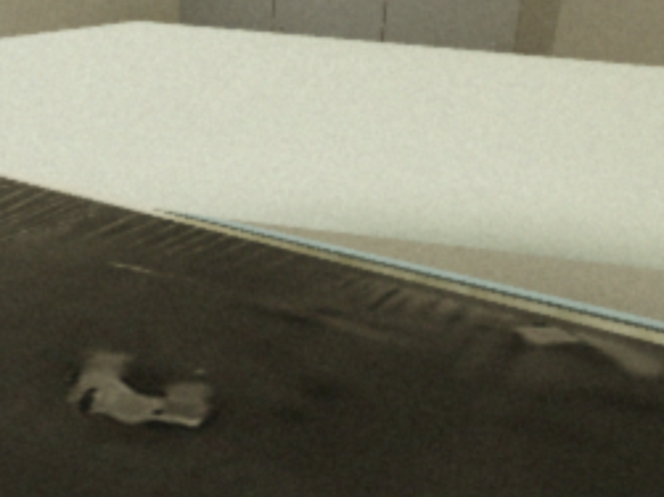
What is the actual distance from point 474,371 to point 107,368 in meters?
0.134

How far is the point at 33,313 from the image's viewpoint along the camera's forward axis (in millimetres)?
344

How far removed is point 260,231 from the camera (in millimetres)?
460

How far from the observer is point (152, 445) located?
0.265 metres

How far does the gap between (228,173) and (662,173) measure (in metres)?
0.287

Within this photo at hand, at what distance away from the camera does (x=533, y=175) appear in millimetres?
609

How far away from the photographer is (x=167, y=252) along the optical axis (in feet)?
1.388

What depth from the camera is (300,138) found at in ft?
2.203

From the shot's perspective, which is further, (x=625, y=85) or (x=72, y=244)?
(x=625, y=85)

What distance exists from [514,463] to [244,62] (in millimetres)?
816

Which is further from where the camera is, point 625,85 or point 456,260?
point 625,85

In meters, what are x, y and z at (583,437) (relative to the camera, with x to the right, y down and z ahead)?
(0.077, 0.060, 0.301)

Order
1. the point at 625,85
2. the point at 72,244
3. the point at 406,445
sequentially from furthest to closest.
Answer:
the point at 625,85 > the point at 72,244 > the point at 406,445

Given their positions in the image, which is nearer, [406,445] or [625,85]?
[406,445]

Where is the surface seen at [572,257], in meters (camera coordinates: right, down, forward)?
(0.114, 0.004, 0.463)

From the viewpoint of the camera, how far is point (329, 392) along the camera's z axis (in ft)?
1.016

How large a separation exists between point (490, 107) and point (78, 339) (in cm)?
57.9

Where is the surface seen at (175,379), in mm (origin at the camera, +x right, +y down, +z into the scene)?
(-56, 47, 306)

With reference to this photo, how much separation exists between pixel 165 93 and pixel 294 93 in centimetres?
12.5

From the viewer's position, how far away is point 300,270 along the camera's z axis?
41.5 centimetres

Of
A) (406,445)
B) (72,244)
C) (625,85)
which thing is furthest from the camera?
(625,85)

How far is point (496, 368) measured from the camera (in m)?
0.341

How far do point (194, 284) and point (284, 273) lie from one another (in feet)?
0.147
